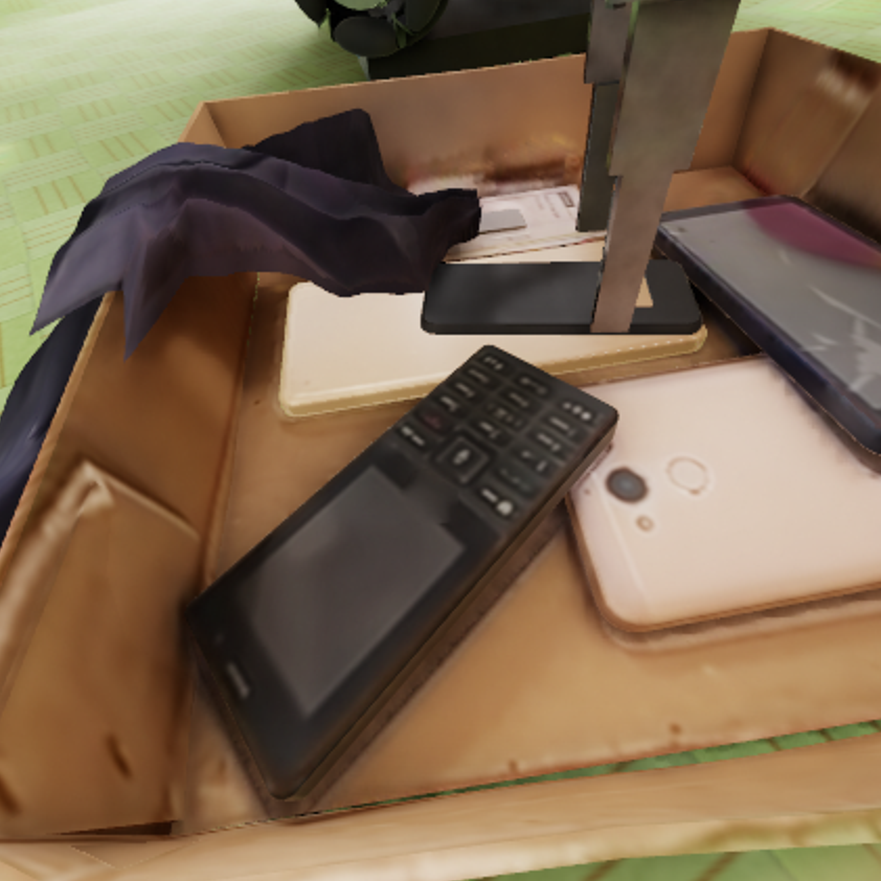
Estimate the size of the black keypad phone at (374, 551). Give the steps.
True size: about 13.3 cm
Endpoints: (232, 718), (533, 366)
Size in the image = sqrt((533 - 232)^2 + (718 - 366)^2) = 463 px
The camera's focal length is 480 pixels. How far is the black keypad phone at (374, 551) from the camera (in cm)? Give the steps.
Distance = focal length * true size / size in the image = 480 * 13.3 / 463 = 13.8 cm
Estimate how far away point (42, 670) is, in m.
0.087
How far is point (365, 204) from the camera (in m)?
0.206
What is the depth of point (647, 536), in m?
0.137
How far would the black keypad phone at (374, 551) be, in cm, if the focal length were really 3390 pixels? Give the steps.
Distance = focal length * true size / size in the image = 3390 * 13.3 / 463 = 97.4 cm
